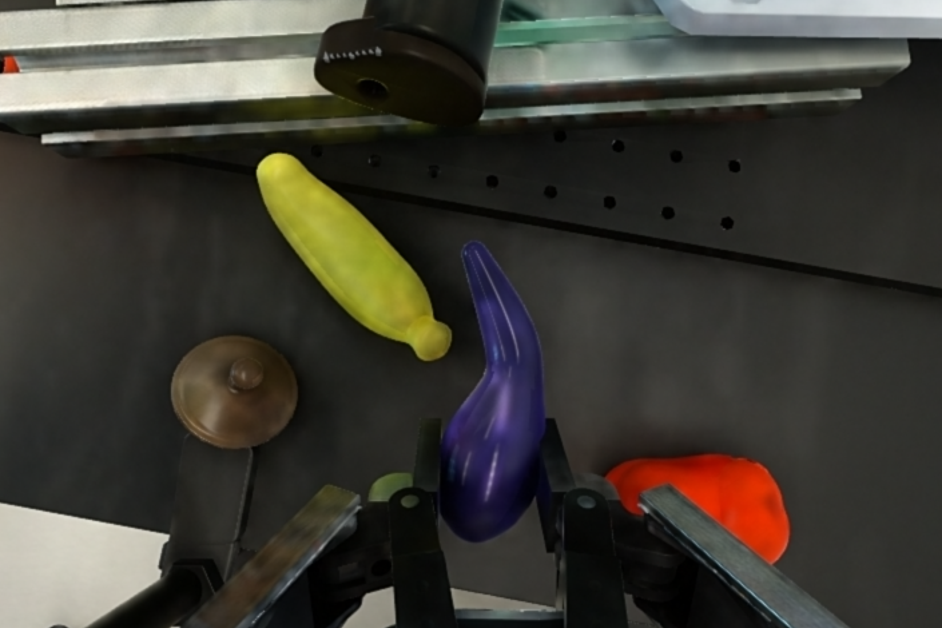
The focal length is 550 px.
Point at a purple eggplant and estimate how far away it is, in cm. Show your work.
Location: (499, 485)
Endpoints: (481, 542), (509, 282)
Apparent size = sqrt((509 - 481)**2 + (542 - 282)**2) = 262 px
Actual size ~ 8.0 cm
Distance from the camera = focal length * actual size / apparent size = 550 * 8.0 / 262 = 16.8 cm
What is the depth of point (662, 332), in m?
0.24
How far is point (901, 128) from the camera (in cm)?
23.8
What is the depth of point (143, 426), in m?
0.23
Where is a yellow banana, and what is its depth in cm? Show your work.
Location: (362, 250)
Endpoints: (261, 161), (440, 356)
Apparent size = sqrt((440 - 261)**2 + (356 - 161)**2) = 265 px
Actual size ~ 9.7 cm
Distance from the camera = focal length * actual size / apparent size = 550 * 9.7 / 265 = 20.1 cm
